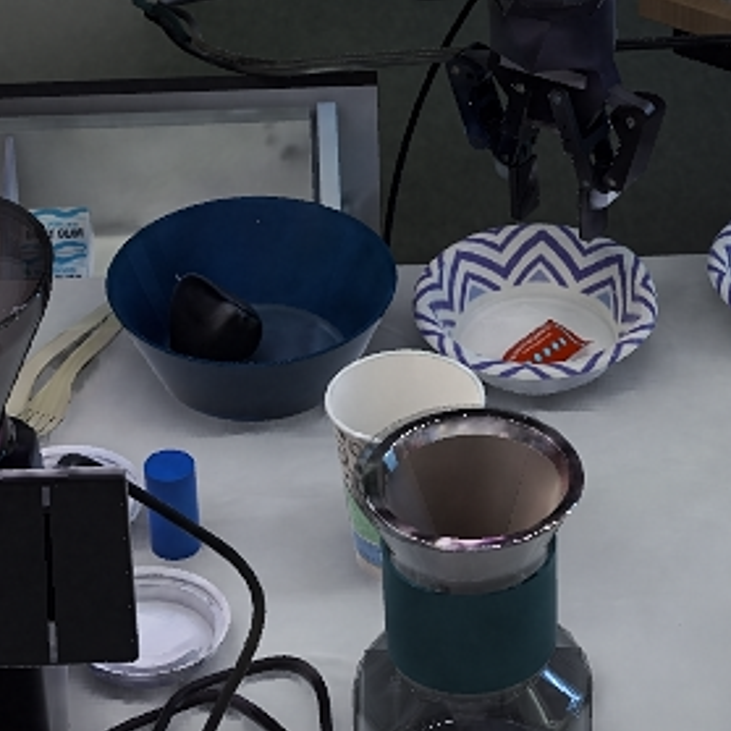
In camera coordinates, the glass coffee maker near [512, 664] has a depth of 6.7 feet.
In this image, the depth of the patterned paper bowl near [470, 326] is roughly 8.3 feet.
Of the spot at [425, 467] and the spot at [103, 145], the lower depth value goes to the spot at [425, 467].
The actual distance between the spot at [425, 467] and the patterned paper bowl near [470, 326] is close to 1.6 feet.
The camera is separated from the spot at [205, 585] by 7.6 feet.
